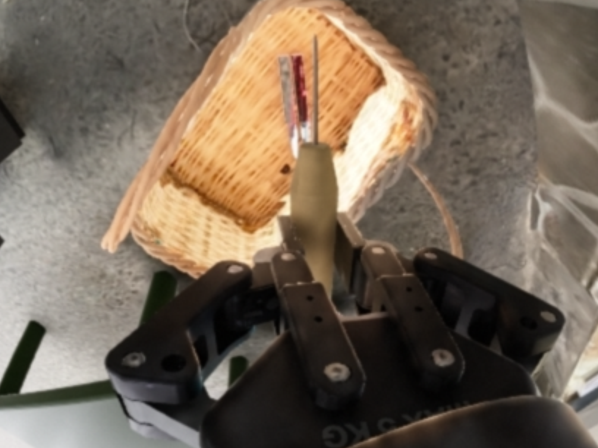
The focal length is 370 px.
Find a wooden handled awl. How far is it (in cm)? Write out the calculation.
Location: (317, 226)
Edge pixels: (294, 166), (334, 166)
Span in the image = 334 - 294 = 40 px
Actual span: about 1.6 cm
Distance = focal length * actual span / span in the image = 370 * 1.6 / 40 = 14.8 cm
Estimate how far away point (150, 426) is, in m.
0.08
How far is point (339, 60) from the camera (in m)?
0.31
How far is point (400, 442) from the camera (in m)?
0.04
